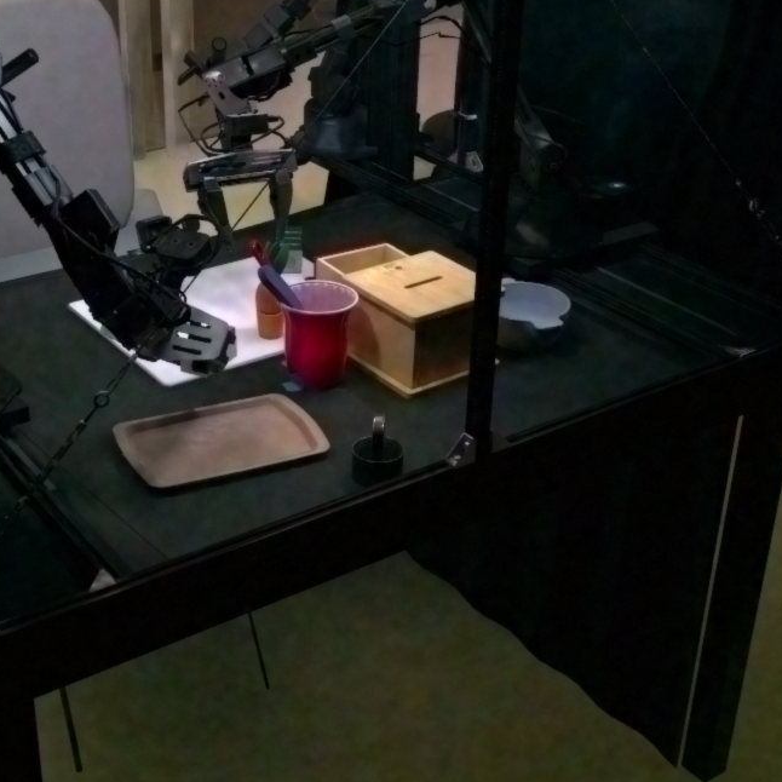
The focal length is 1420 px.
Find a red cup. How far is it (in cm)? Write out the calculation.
Position in the image: (320, 337)
Opposite edges: (315, 279), (321, 387)
Span in pixels = sqrt((321 - 315)**2 + (387 - 279)**2) = 108 px
Physical span ~ 13.5 cm
Depth = focal length * physical span / span in pixels = 1420 * 13.5 / 108 = 177.5 cm
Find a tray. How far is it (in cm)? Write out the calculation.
Position in the image: (220, 444)
Opposite edges: (125, 459), (315, 422)
Span in pixels = sqrt((315 - 125)**2 + (459 - 422)**2) = 194 px
Physical span ~ 22.7 cm
Depth = focal length * physical span / span in pixels = 1420 * 22.7 / 194 = 166.2 cm
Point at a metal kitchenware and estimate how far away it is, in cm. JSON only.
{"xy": [372, 461], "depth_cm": 152.6}
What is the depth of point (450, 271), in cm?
178.9
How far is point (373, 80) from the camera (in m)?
2.413
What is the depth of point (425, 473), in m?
1.535
